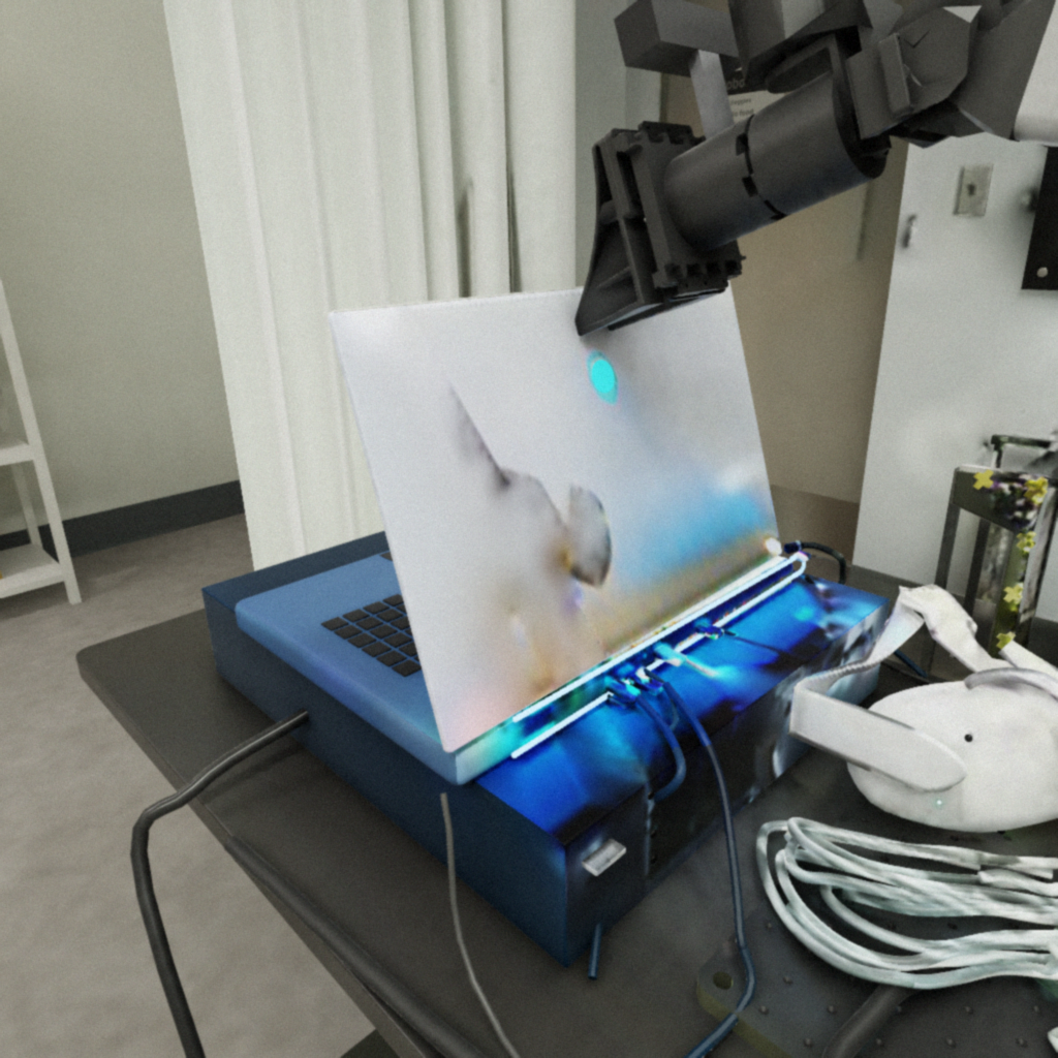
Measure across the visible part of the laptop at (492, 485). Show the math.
Actual size: about 28.0 cm
Opposite edges: (438, 300), (564, 726)
Apparent size = sqrt((564 - 438)^2 + (726 - 300)^2) = 444 px
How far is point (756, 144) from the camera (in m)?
0.406
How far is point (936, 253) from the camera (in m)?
2.040
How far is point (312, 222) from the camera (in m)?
1.597
